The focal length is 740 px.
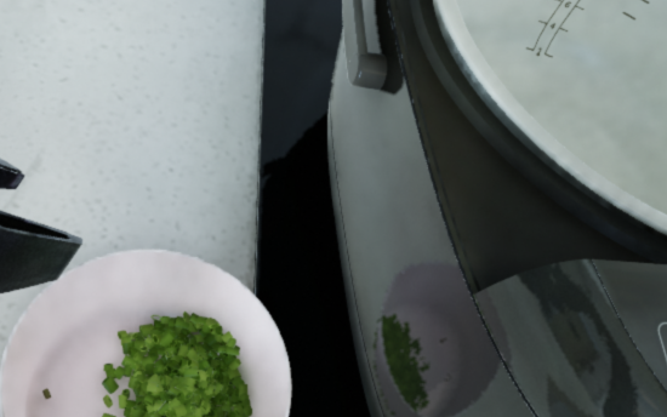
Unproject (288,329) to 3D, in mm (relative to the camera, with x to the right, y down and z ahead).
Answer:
(-24, 62, 383)

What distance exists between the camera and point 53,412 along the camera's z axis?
32.5cm

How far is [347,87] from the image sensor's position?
0.359 meters

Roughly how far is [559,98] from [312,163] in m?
0.162

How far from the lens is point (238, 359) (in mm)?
355

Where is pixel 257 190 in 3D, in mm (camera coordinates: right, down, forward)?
(-44, -10, 429)

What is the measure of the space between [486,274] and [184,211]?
0.214 m

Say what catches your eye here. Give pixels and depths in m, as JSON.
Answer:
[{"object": "green chopped scallions", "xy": [174, 395], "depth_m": 0.336}]

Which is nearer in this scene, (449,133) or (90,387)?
(449,133)

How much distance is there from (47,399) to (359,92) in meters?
0.196

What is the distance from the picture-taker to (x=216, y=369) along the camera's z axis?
35.5 centimetres

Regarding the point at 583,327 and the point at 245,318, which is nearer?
the point at 583,327

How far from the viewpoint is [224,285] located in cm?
34.3

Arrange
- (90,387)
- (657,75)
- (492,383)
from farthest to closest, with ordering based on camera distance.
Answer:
1. (657,75)
2. (90,387)
3. (492,383)

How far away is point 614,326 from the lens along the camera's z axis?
19.8 centimetres

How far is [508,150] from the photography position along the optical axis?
0.887 ft

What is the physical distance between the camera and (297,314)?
0.390 metres

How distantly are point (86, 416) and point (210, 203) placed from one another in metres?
0.135
